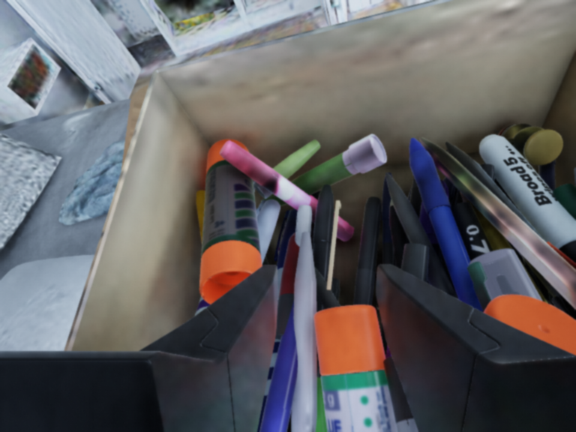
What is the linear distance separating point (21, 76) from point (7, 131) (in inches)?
9.96

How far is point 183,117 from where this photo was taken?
0.641ft

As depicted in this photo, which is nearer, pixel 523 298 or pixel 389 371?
pixel 523 298

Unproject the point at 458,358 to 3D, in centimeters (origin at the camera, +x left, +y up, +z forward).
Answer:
(-2.9, -2.5, 6.1)

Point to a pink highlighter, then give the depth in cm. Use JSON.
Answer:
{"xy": [241, 158], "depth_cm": 17.4}

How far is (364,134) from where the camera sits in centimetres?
21.1

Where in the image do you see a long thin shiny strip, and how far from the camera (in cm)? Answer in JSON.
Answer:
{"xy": [529, 243], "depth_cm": 12.7}

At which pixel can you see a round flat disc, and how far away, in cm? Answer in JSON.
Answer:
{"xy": [535, 152], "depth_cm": 16.9}

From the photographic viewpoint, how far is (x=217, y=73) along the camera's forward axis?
0.176m

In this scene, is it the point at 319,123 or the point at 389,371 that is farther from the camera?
the point at 319,123

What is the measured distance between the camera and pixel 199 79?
0.179 m

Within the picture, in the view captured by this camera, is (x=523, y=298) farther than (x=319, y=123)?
No

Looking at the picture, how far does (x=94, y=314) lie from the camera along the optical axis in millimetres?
121

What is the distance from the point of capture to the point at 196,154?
0.205 metres

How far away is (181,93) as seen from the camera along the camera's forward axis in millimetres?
187

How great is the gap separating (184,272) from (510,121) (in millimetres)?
196

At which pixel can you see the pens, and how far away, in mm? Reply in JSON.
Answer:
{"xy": [354, 163], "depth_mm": 185}

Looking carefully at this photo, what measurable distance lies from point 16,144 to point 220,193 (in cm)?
131.8

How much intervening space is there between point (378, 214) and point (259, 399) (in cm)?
13.7

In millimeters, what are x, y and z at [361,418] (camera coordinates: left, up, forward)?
(-25, -68, 120)

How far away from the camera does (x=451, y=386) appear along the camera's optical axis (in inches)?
2.53
